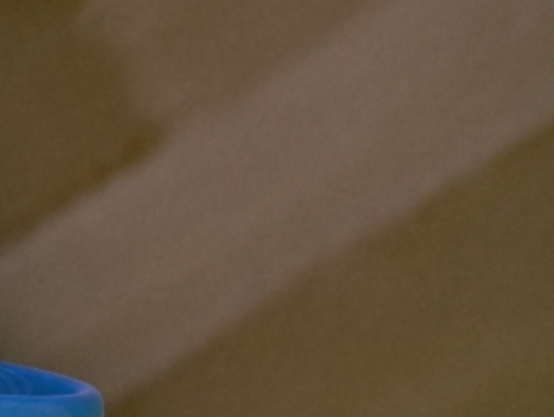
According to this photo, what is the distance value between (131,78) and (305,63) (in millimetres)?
50

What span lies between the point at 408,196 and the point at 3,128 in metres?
0.117

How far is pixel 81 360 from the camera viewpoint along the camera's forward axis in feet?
0.794

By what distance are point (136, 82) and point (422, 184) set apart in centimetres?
8.6

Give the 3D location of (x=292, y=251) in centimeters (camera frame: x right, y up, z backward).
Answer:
(0.4, -1.2, -24.4)

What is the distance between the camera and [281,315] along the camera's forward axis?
243 millimetres

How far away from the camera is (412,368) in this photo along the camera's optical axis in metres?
0.242

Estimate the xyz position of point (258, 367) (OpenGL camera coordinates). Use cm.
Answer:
(-0.5, -4.4, -24.2)

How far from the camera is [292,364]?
24.2 cm

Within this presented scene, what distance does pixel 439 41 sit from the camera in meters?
0.249

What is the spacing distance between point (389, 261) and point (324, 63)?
0.058m

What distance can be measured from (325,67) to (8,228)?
0.101 m

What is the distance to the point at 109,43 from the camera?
0.249 meters

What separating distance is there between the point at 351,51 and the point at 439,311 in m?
0.077

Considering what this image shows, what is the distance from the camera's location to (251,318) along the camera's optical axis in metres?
0.243

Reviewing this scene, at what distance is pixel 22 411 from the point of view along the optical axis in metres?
0.163

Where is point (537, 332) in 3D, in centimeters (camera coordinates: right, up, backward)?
(7.1, -3.4, -24.3)

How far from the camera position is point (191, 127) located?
24.7cm
